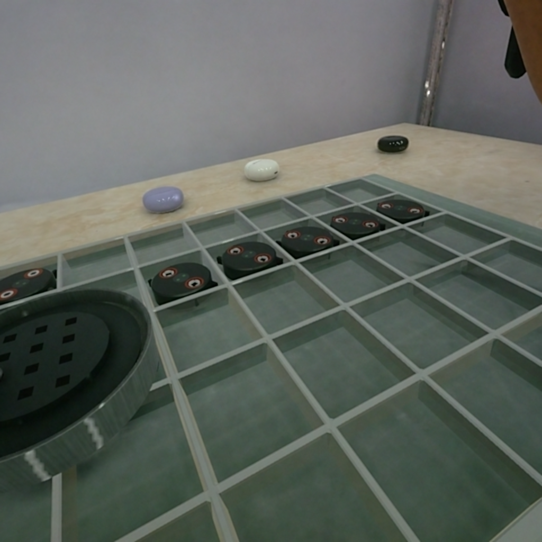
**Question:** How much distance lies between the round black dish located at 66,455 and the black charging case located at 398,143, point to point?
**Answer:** 22.1 in.

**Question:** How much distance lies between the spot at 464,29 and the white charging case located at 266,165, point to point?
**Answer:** 20.2 in.

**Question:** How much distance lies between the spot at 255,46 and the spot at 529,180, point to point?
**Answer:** 17.2 in.

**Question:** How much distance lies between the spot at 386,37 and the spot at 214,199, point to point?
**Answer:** 19.4 in.

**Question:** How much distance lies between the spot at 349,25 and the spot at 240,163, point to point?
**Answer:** 12.3 in.

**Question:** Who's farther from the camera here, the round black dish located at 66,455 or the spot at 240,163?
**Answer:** The spot at 240,163.

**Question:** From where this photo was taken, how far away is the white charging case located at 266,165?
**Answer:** 18.8 in.

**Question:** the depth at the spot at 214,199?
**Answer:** 17.3 in.

